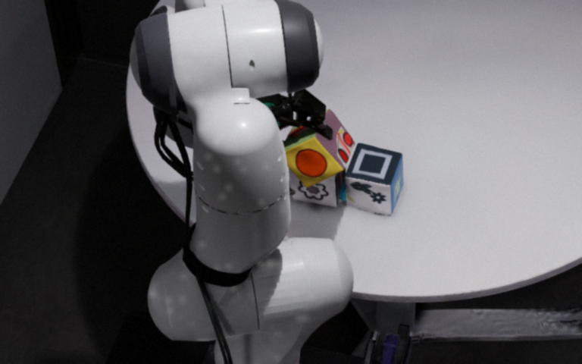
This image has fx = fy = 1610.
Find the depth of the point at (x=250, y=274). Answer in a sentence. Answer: Seen from the camera, the point at (x=250, y=274) lies at a depth of 1.96 meters.
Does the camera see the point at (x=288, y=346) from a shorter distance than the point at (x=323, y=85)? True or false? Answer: true
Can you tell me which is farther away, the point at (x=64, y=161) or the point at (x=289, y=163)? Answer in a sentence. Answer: Of the point at (x=64, y=161) and the point at (x=289, y=163), the camera is farther from the point at (x=64, y=161).
